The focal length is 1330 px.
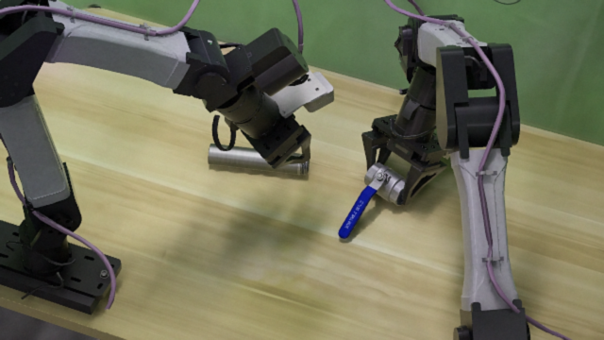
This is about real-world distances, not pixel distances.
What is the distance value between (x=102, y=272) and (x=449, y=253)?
1.614 feet

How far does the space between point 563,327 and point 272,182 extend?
476 millimetres

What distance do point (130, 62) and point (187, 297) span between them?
1.308 ft

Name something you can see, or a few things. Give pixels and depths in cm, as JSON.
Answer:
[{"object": "silver ball valve", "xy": [385, 181], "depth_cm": 191.9}]

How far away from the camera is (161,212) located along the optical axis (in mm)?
1929

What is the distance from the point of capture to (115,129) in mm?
2040

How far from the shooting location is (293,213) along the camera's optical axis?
1936mm

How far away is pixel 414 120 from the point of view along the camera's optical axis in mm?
1880

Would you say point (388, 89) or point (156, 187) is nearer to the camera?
point (156, 187)

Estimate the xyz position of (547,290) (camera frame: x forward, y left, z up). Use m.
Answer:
(1.856, -0.344, -0.168)

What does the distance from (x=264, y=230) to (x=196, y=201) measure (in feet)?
0.374

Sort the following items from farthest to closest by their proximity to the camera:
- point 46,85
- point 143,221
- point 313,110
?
1. point 46,85
2. point 143,221
3. point 313,110

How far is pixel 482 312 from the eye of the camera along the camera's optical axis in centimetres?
158.9

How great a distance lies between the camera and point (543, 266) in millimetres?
1884

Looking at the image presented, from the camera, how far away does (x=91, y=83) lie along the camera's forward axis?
2.108 metres

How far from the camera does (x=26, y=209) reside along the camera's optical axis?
1.776 m

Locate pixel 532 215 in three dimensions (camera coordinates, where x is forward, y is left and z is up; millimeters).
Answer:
(1949, -339, -67)

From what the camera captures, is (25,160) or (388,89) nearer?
(25,160)
